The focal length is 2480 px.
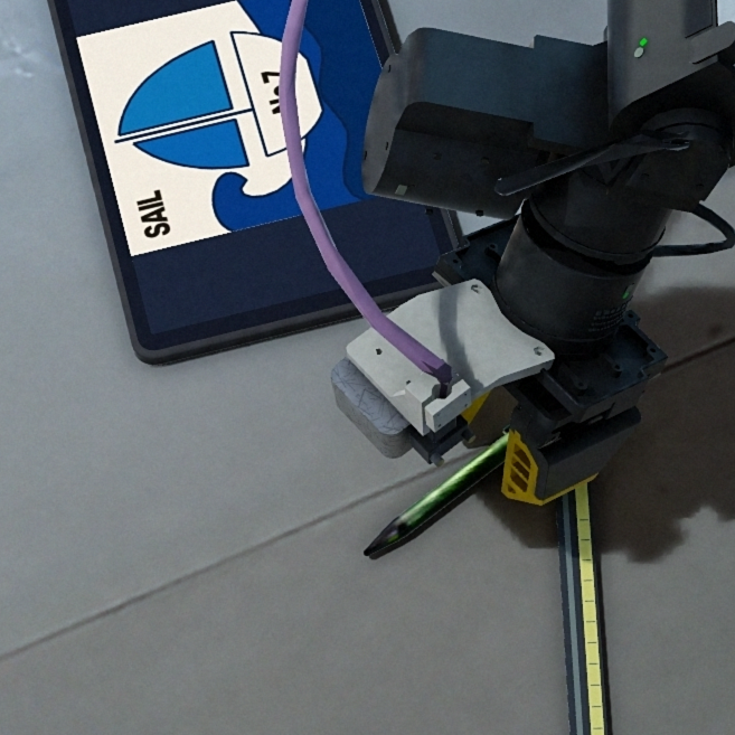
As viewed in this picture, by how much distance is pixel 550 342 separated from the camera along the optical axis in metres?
1.034

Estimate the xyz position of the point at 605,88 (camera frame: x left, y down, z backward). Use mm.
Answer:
(-93, -108, -967)

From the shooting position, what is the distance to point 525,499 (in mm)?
1092

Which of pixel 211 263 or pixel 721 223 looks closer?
pixel 721 223

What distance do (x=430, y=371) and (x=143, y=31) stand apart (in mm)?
358

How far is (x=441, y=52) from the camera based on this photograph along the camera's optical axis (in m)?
0.953

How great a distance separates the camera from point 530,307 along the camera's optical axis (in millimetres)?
1027

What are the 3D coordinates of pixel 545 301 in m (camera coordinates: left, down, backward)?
(-0.073, -0.027, -1.022)

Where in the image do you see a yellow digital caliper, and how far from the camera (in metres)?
(593, 734), 1.062 metres

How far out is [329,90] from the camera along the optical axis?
1.235m

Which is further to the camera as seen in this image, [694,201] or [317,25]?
[317,25]

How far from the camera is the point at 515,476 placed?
1.093 metres

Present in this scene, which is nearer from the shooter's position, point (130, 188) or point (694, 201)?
point (694, 201)

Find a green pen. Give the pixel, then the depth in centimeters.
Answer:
(497, 452), 112.9 centimeters

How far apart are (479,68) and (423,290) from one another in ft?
0.770

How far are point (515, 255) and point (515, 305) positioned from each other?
0.021 metres

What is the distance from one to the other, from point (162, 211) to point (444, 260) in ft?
0.648

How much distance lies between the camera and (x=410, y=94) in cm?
94.5

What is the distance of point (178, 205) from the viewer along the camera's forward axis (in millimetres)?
1204
